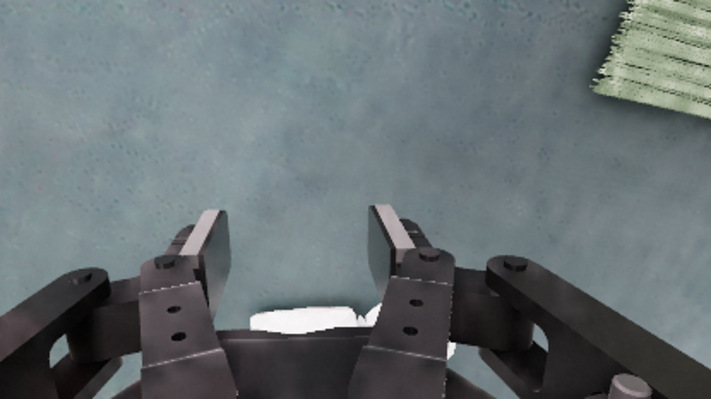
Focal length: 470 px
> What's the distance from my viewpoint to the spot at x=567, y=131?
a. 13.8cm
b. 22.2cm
b
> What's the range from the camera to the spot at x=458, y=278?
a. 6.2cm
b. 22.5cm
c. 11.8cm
c
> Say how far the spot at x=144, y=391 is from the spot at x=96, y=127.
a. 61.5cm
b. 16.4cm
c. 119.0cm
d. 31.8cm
b
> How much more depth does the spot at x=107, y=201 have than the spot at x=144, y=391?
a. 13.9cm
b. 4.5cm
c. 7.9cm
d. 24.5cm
a
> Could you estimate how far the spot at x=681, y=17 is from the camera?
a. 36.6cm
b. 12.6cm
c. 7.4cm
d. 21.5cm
d
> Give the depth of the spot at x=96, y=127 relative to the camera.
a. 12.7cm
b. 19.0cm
b
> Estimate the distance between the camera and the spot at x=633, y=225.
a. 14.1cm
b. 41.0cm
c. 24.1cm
c
